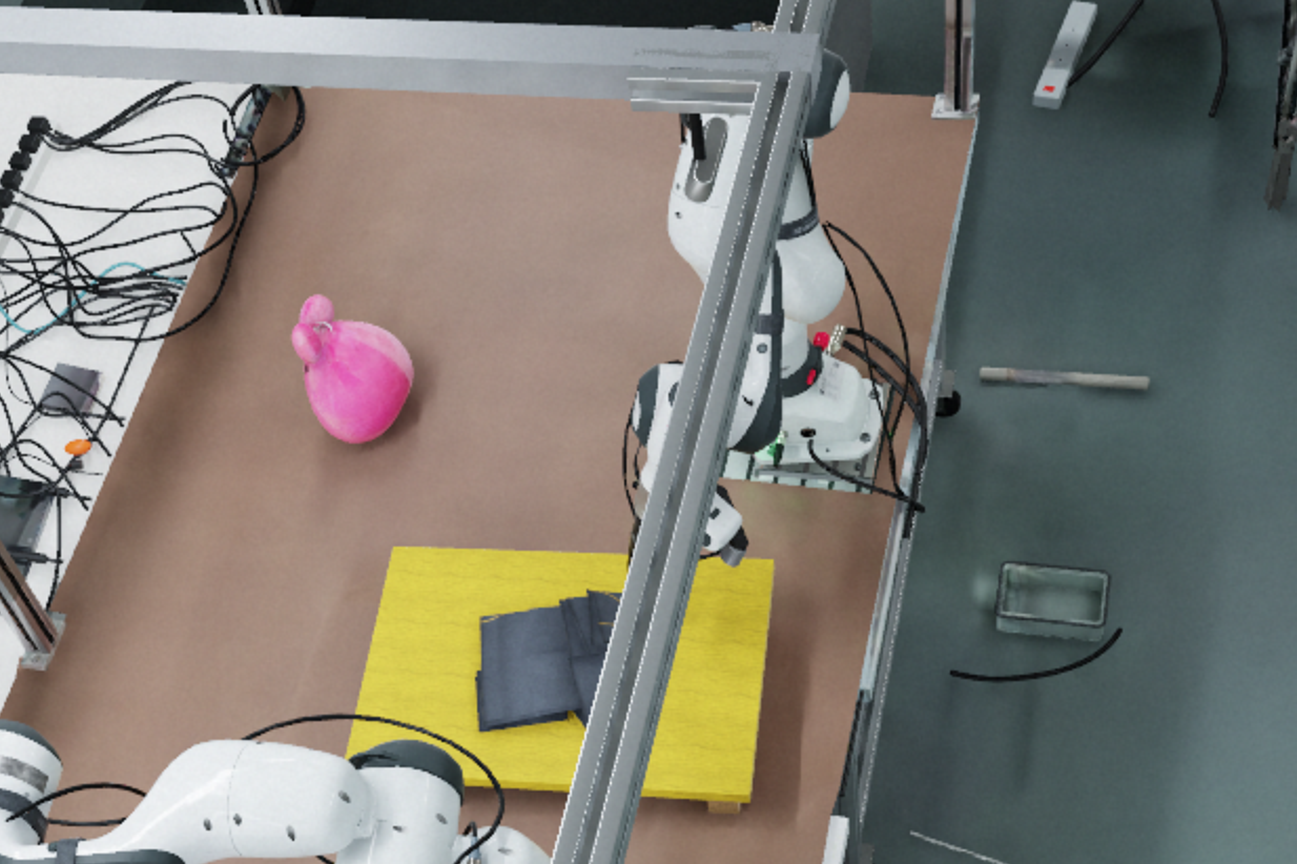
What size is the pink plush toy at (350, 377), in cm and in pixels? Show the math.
Actual size ≈ 18.8 cm
Edge pixels: (294, 347), (401, 406)
Size in pixels = √((401 − 294)² + (406 − 347)²) = 122 px
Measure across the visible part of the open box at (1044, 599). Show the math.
Actual size ≈ 18.7 cm
Edge pixels: (996, 594), (1107, 606)
Size in pixels = √((1107 − 996)² + (606 − 594)²) = 112 px
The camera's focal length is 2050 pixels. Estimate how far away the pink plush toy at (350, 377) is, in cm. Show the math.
Distance = focal length × actual size / size in pixels = 2050 × 18.8 / 122 = 315.9 cm
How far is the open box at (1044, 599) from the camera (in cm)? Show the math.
Distance = focal length × actual size / size in pixels = 2050 × 18.7 / 112 = 342.3 cm
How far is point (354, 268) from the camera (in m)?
3.325
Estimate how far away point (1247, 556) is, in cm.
359.7
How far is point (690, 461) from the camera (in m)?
1.532
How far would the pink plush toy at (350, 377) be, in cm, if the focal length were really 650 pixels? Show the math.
Distance = focal length × actual size / size in pixels = 650 × 18.8 / 122 = 100.2 cm
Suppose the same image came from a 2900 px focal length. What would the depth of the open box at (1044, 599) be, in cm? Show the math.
Distance = focal length × actual size / size in pixels = 2900 × 18.7 / 112 = 484.2 cm
